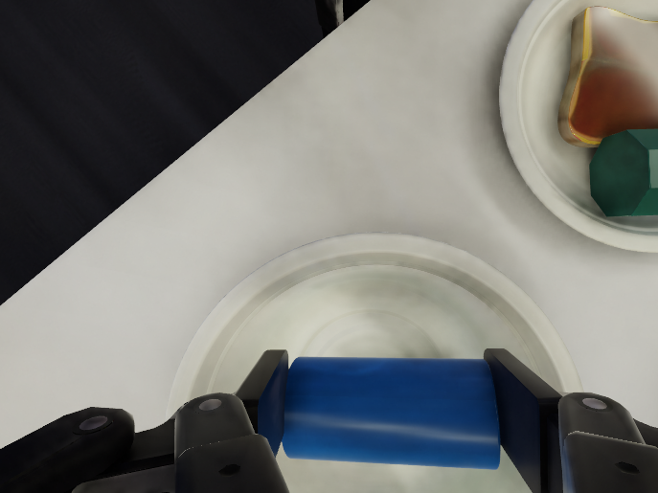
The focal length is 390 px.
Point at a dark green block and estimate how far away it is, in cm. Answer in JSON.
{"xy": [648, 173], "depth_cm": 15.9}
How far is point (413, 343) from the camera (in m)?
0.196
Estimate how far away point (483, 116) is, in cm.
20.3
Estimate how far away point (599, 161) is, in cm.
18.9
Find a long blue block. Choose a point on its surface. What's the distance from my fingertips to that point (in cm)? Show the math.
Where the fingertips would meet: at (385, 374), depth ≈ 12.3 cm
Long blue block: at (322, 400), depth ≈ 11.1 cm
Forward = object depth - fingertip depth = 11.1 - 12.3 = -1.2 cm
Right of the fingertips ≈ -1.9 cm
Down from the fingertips ≈ 0.2 cm
Total distance = √(forward² + right² + down²) = √((-1.2)² + (-1.9)² + 0.2²) = 2.3 cm
